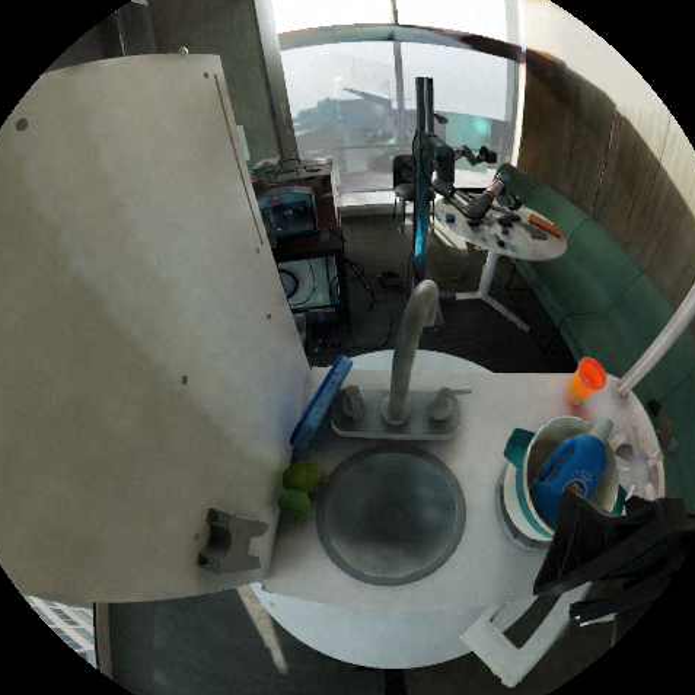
real distance the orange cup located at (596, 381) to the sink basin located at (402, 490): 31cm
the sink basin located at (402, 490) depth (from camera): 32cm
the blue sponge located at (328, 392) camera distance: 30cm
measured depth of the orange cup located at (596, 381): 28cm
